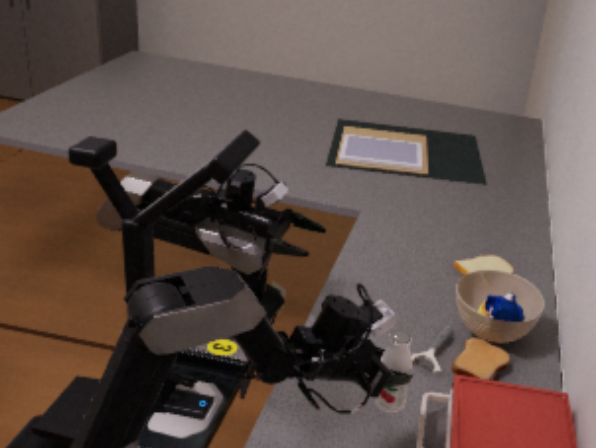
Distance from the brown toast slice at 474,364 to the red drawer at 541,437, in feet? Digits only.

0.8

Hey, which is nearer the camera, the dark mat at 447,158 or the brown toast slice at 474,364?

brown toast slice

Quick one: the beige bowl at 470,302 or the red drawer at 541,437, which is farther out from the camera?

beige bowl

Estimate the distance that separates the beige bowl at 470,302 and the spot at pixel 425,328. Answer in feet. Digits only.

0.4

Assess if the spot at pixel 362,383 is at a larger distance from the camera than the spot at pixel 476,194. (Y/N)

N

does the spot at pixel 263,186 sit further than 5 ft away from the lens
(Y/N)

Y

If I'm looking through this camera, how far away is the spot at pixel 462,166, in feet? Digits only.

7.4

